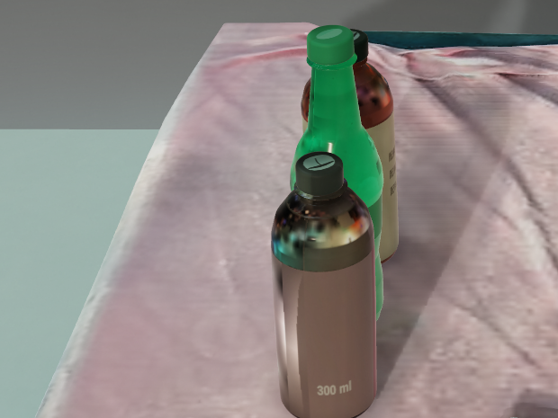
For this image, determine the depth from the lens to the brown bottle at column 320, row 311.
Approx. 87.7 cm.

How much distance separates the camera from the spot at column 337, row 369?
Approx. 90.5 cm.

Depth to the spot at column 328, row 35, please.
Approx. 90.1 cm.

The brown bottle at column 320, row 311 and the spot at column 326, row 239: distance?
Approx. 5.2 cm.

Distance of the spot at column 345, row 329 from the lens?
Approx. 88.8 cm.

